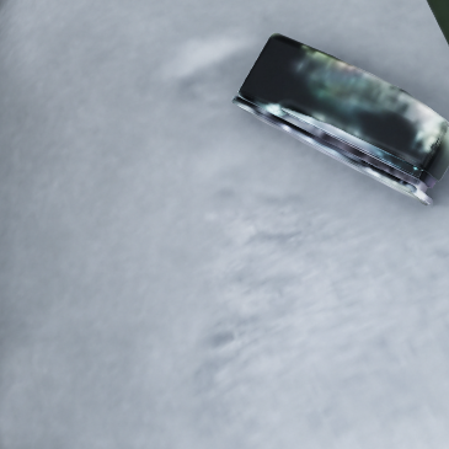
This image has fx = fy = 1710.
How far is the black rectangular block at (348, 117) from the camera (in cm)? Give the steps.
Real size ≈ 6.0 cm
Edges: (329, 155), (371, 73)
Apparent size = √((371 − 329)² + (155 − 73)²) = 92 px
Distance from the camera = focal length × real size ÷ apparent size = 1710 × 6.0 ÷ 92 = 111.5 cm
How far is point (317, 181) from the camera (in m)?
1.141
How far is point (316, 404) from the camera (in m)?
1.041
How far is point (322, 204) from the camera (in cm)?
112.7
